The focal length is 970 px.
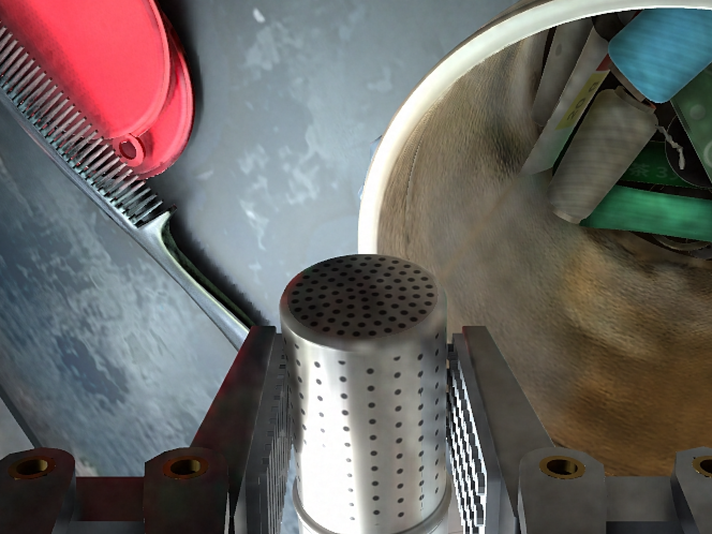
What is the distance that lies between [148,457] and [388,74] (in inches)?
11.43

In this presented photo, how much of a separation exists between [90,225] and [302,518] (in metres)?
0.31

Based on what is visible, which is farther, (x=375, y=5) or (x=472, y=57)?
(x=375, y=5)

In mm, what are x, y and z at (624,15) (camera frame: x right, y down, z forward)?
(80, -75, 289)

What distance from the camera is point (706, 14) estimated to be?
260 mm

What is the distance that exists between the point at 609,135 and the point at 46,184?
284 millimetres

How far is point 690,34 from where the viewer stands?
0.862 ft

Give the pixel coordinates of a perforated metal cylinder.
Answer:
[389,415]

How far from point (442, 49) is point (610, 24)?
74 mm

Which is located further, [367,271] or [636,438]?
[636,438]

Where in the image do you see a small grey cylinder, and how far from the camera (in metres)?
[601,139], 0.306 metres

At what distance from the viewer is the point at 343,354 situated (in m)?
0.16

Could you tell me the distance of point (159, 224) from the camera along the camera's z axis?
43.2cm

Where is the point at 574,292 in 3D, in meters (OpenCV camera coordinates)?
(0.071, 0.008, 0.314)

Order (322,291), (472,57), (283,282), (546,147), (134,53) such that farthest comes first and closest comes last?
(283,282), (134,53), (546,147), (472,57), (322,291)

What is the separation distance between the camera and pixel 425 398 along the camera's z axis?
0.560ft

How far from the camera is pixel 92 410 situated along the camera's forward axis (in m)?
0.55

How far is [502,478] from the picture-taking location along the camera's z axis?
0.14 m

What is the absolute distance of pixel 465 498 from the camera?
0.15 meters

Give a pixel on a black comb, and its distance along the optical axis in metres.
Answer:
[158,231], 0.435 metres
